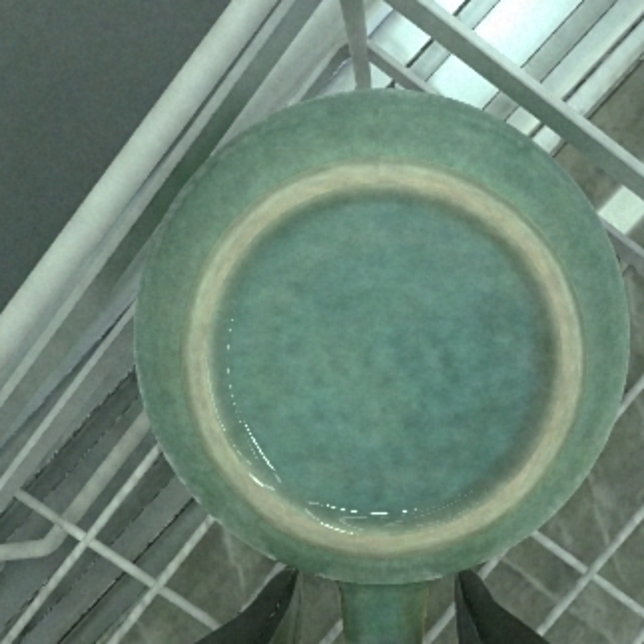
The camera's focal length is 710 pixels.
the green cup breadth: 9 cm
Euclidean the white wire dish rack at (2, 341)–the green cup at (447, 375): 7 cm
